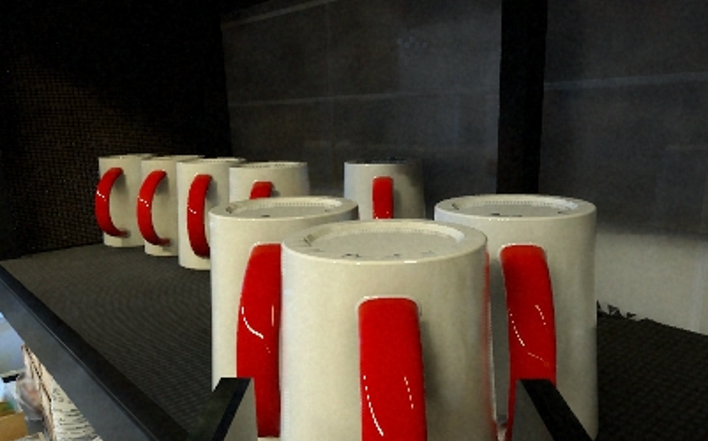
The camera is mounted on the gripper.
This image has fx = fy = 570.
The distance between the lens and the white mug at (354, 300) is 17.3 cm.
The direct distance between the spot at pixel (173, 126) and the white mug at (354, 300) works out to 73.1 cm.
The real-world distance between the spot at pixel (594, 277) and the spot at pixel (331, 422) is approximately 14.0 cm.
Relative to the camera, the spot at pixel (228, 277) sits at a depth of 26.2 cm.
